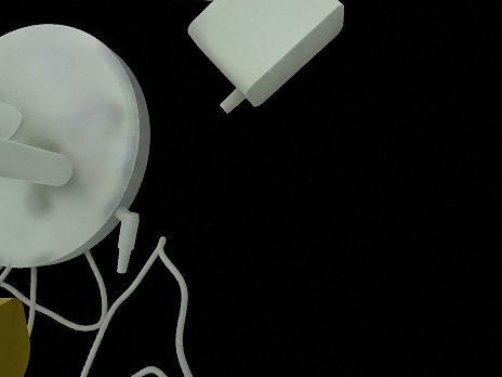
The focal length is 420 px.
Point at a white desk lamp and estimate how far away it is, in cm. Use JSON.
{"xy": [37, 156], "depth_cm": 21.5}
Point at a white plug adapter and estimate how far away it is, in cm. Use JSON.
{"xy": [271, 24], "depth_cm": 21.0}
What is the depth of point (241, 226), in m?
0.229
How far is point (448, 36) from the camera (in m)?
0.216
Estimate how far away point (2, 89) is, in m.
0.265
